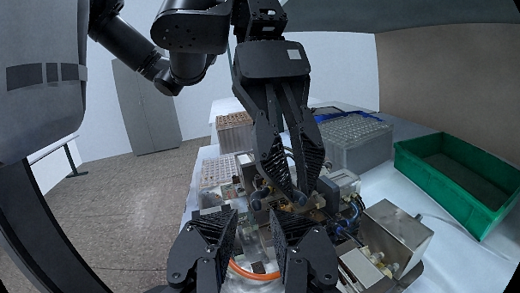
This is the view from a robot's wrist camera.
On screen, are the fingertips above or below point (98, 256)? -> above
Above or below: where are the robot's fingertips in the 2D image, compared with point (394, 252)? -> above
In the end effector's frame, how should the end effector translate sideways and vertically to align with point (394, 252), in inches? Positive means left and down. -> -7.1, 3.4
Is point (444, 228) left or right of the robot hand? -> right
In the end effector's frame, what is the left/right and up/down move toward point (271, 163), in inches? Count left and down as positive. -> -0.7, -1.4
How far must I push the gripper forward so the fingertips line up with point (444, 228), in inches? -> 3.3
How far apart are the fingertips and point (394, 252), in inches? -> 7.9
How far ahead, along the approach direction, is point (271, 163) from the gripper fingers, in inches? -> 1.6
